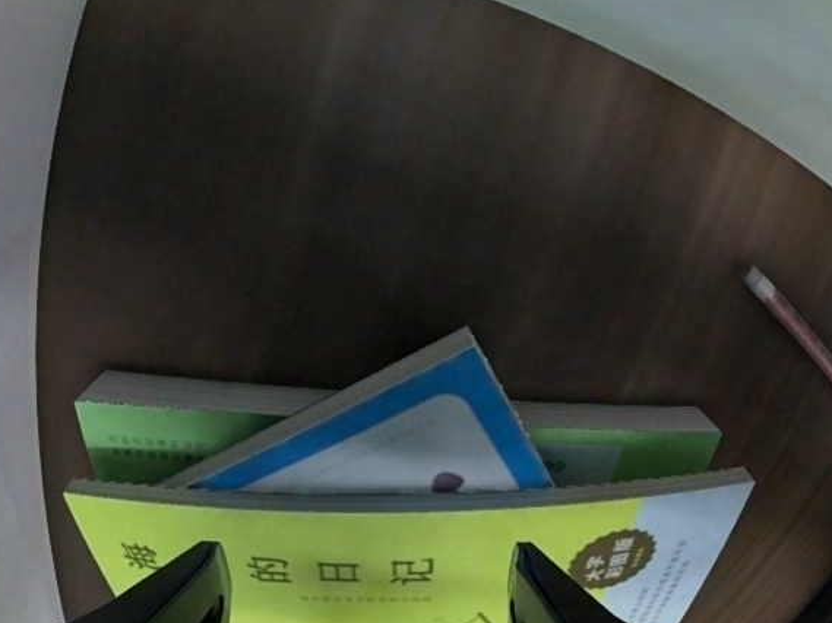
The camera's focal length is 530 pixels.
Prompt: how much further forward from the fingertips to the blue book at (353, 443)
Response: About 4.8 cm

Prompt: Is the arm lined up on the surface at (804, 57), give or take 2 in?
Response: No

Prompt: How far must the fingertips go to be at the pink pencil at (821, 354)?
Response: About 20.4 cm

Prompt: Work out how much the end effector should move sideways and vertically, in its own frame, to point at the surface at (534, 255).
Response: 5.0 cm right and 5.0 cm up

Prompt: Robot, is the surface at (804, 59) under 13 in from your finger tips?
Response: Yes

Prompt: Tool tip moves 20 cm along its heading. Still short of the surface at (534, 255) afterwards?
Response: No

